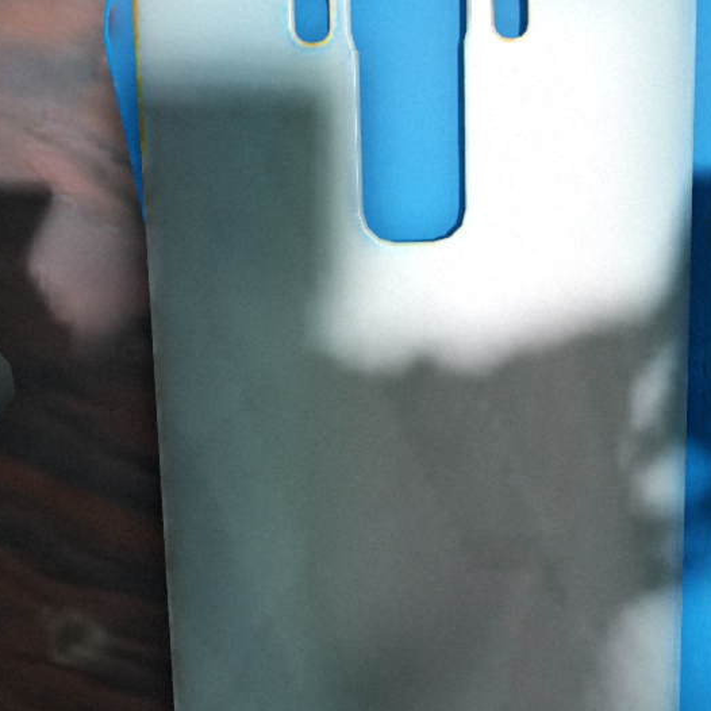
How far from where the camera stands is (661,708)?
0.142 meters

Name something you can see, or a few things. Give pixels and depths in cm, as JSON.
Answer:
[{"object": "phone back cover", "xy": [441, 438], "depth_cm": 13.1}]

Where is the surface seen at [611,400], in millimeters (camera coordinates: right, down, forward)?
(33, 6, 131)

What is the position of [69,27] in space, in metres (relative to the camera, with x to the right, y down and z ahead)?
(-0.037, -0.042, 0.129)

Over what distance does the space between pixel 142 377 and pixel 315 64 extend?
0.161ft

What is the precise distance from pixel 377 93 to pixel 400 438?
44 mm

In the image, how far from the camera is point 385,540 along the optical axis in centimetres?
13.5

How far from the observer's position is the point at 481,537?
13.5cm

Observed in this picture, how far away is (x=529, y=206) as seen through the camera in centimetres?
12.4

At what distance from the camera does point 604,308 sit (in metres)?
0.128

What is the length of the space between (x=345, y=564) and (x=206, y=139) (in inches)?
2.28

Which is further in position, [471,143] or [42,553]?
[42,553]

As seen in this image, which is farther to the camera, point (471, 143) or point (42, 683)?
point (42, 683)

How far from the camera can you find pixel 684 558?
140mm

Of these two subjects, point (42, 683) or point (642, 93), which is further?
point (42, 683)

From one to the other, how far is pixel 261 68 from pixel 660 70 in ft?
0.162

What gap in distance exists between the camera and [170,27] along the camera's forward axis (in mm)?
123

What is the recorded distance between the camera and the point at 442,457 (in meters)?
0.132
